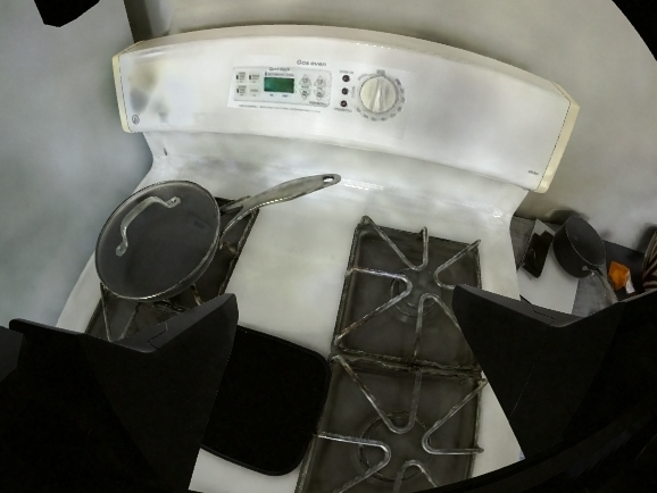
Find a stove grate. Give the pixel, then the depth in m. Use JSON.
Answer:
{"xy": [360, 224], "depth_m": 0.475}

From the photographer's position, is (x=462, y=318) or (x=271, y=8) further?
(x=271, y=8)

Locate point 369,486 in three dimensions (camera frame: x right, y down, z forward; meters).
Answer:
(0.053, 0.308, 0.281)

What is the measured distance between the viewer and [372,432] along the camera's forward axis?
0.981ft

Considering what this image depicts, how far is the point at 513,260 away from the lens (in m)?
0.44

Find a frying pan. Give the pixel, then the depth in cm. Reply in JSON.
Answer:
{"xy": [300, 184], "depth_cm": 37.4}

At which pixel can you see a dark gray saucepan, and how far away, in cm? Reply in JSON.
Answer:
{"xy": [574, 259], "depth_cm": 56.7}

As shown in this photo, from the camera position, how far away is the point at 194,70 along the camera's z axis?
35.2 centimetres

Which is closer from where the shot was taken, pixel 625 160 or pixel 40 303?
pixel 40 303

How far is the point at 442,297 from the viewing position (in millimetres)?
436

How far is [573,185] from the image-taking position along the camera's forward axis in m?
0.60

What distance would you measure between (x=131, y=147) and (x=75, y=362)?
646 millimetres

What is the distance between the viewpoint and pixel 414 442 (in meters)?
0.29

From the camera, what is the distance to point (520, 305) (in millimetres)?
77

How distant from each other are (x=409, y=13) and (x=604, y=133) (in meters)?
0.55

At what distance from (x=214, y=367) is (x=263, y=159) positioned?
0.48 metres

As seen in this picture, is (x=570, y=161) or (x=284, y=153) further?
(x=570, y=161)

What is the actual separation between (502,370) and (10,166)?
1.867 feet

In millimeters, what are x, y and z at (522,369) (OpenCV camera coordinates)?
(57, 37, 67)

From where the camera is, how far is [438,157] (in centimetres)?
37.9
